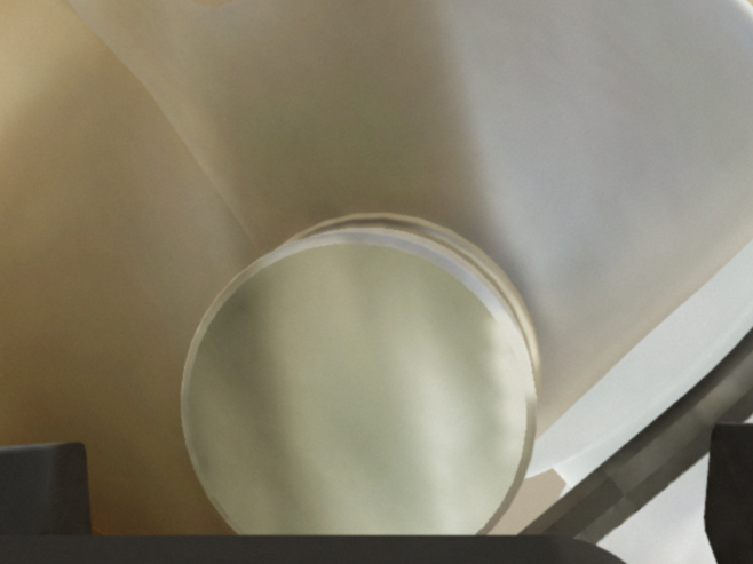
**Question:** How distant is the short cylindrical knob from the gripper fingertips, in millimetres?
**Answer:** 17mm

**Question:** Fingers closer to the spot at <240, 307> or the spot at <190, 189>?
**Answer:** the spot at <240, 307>

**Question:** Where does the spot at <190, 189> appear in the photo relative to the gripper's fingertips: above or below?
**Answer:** above

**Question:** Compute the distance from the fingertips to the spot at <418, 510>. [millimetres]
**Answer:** 12mm

